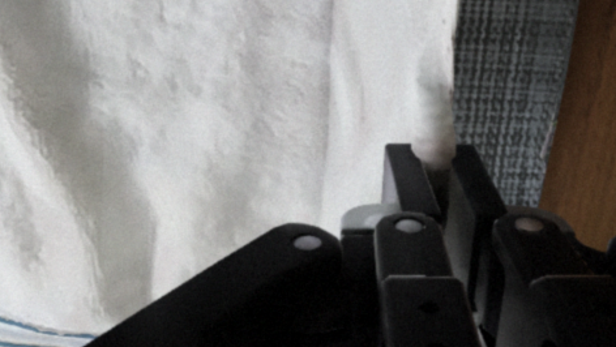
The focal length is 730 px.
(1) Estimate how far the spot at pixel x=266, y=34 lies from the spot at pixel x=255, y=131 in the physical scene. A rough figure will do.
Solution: approximately 3 centimetres
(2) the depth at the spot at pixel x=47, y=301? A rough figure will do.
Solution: approximately 28 centimetres
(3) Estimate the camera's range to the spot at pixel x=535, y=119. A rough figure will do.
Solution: approximately 25 centimetres
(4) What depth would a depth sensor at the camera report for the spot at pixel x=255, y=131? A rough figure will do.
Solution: approximately 25 centimetres
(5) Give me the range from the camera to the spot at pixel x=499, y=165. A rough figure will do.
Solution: approximately 26 centimetres
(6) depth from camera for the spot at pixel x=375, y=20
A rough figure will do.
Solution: approximately 20 centimetres
